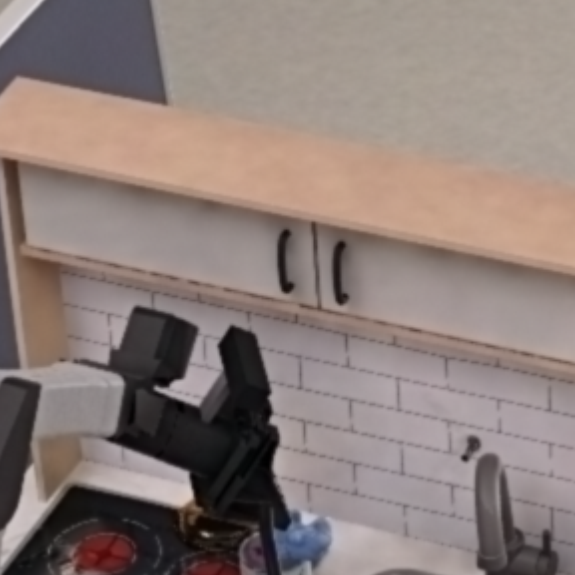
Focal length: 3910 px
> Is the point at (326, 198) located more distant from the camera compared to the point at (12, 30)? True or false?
False
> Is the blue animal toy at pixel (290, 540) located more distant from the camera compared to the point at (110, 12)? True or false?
False
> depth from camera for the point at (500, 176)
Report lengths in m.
Around 3.39 m
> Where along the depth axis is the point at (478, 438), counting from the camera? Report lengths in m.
Around 3.57 m
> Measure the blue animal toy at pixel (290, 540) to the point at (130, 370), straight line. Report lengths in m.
Around 0.24 m
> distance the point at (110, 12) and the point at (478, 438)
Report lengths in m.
Around 0.81 m
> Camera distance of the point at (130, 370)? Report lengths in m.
Around 3.41 m
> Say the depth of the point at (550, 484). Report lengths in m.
Around 3.57 m
